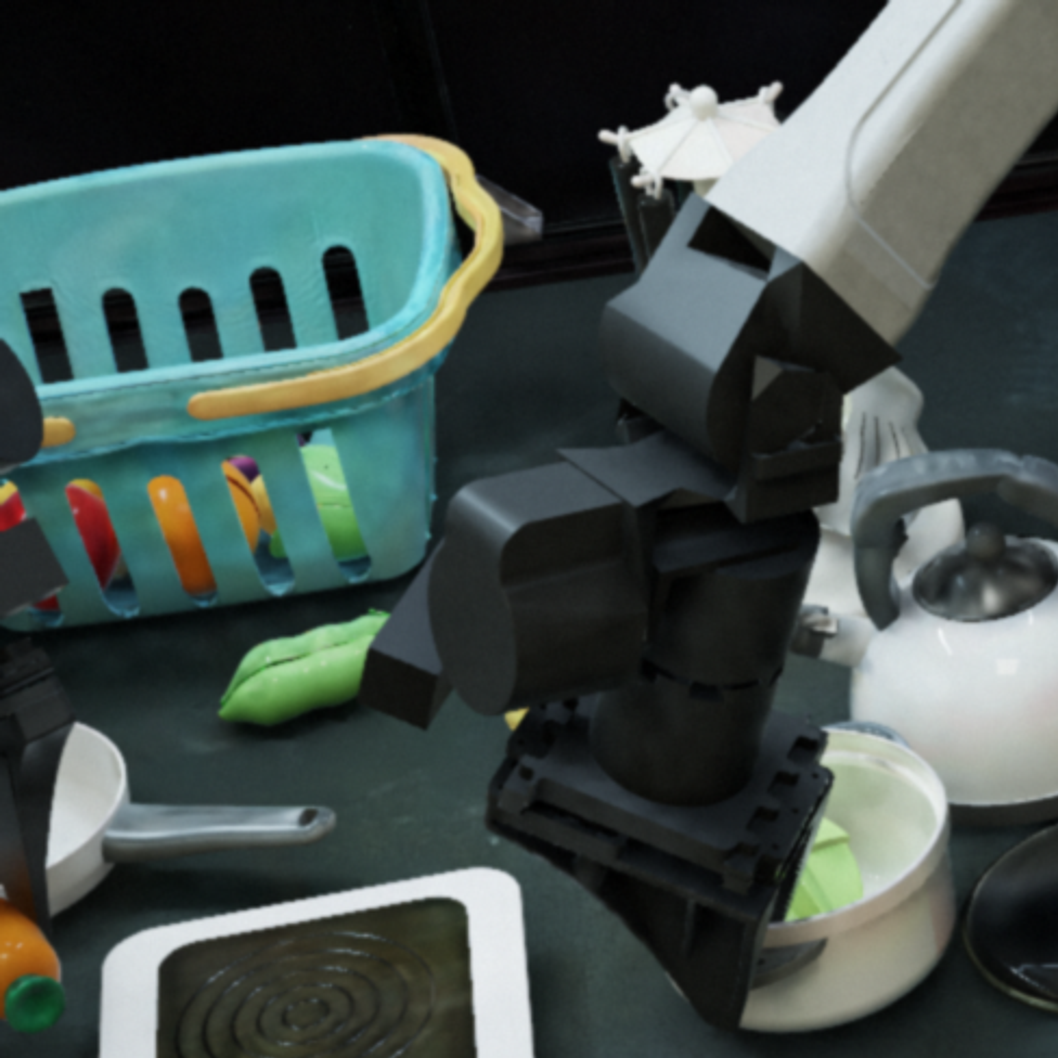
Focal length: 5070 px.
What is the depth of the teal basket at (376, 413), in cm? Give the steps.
Actual size ≈ 19.0 cm
Opposite edges: (222, 154), (270, 598)
Size in pixels = sqrt((270 - 222)^2 + (598 - 154)^2) = 447 px
Distance from the camera = focal length * actual size / size in pixels = 5070 * 19.0 / 447 = 215.5 cm
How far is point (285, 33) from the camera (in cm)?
221.0
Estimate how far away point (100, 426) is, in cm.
198.0
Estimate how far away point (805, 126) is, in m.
1.605
